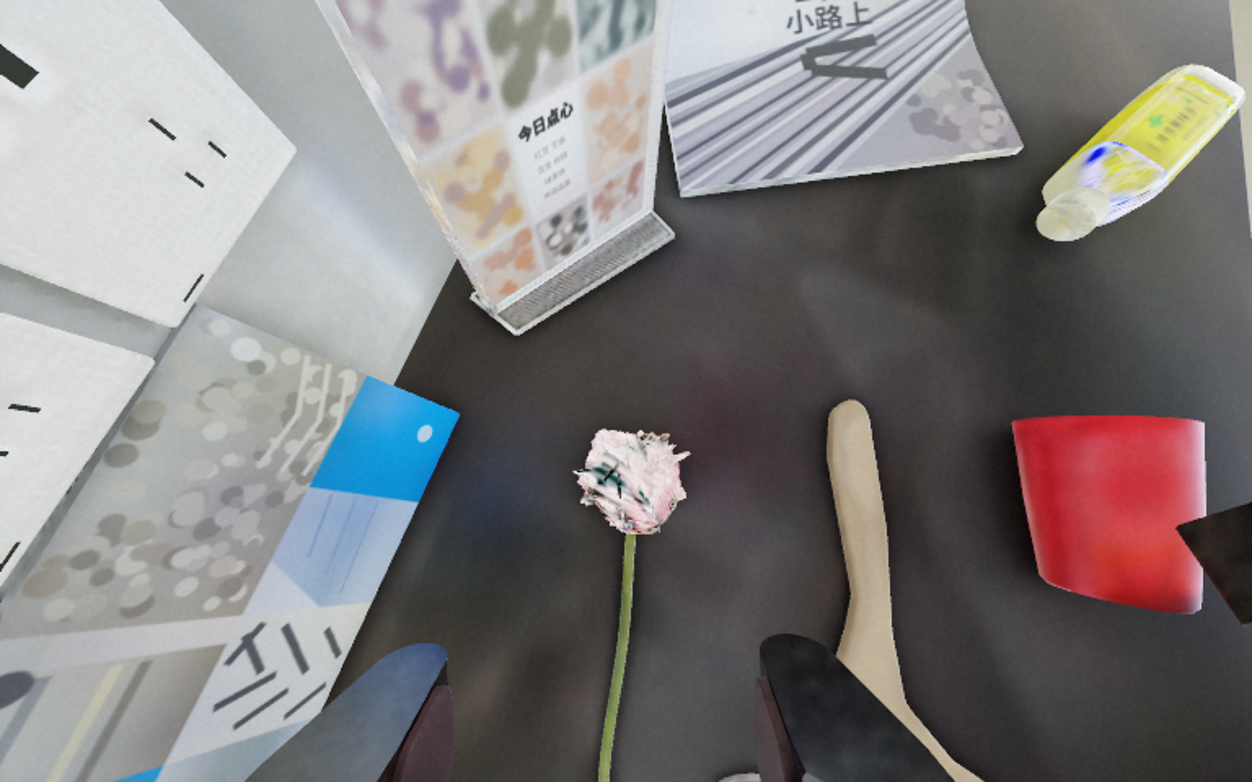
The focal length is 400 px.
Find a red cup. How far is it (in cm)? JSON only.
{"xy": [1101, 548], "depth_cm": 21.5}
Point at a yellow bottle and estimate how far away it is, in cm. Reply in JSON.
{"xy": [1199, 111], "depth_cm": 29.0}
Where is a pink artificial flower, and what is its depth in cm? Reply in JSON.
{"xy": [648, 494], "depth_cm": 21.9}
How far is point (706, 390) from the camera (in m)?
0.29
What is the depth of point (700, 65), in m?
0.36
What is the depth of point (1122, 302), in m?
0.31
